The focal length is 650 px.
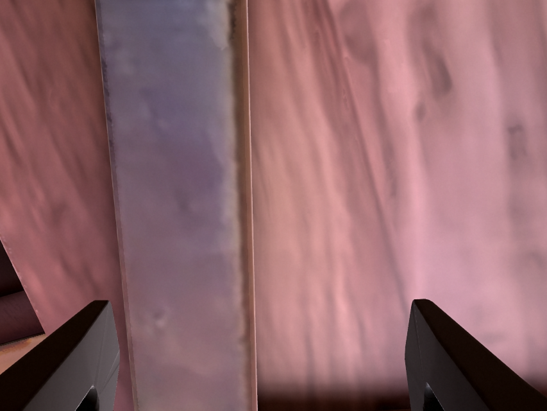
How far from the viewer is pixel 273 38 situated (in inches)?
6.73

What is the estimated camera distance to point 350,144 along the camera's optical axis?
18.1 cm

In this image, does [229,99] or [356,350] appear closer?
[229,99]

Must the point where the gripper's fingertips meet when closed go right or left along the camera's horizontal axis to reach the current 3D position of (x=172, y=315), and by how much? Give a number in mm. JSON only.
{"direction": "left", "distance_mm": 24}

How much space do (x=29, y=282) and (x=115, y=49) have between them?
7.9 cm

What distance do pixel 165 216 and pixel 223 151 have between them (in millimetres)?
22

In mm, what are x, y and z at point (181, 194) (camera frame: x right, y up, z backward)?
(-22, 3, -160)

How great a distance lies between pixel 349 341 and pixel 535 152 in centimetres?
7.8

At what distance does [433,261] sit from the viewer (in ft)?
0.64

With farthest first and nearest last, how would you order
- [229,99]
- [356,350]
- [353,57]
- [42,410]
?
[356,350]
[353,57]
[229,99]
[42,410]

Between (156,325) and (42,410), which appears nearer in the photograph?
(42,410)

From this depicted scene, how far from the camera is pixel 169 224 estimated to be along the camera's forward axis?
16.2 cm

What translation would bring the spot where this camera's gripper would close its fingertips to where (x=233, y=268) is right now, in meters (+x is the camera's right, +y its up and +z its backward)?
(-0.008, 0.006, -0.051)

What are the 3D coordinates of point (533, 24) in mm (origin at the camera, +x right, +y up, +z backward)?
(69, 48, -173)

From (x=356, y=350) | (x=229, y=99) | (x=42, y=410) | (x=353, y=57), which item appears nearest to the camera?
(x=42, y=410)

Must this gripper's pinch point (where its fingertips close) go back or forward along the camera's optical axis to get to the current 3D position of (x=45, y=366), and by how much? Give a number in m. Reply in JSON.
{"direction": "back", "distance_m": 0.030}

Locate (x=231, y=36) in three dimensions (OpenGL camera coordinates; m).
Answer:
(-0.009, 0.038, -0.149)

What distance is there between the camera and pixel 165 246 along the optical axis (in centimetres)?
16.4

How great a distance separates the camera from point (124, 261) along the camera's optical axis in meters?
0.17

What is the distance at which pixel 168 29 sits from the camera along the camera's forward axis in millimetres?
147

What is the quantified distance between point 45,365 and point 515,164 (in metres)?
0.14

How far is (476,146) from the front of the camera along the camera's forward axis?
0.600 ft

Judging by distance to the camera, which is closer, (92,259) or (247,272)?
(247,272)

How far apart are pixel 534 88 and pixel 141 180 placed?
0.356 feet

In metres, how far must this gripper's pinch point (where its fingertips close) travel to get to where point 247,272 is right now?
0.05

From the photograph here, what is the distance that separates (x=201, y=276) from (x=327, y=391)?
67 millimetres

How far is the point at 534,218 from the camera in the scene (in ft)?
0.63
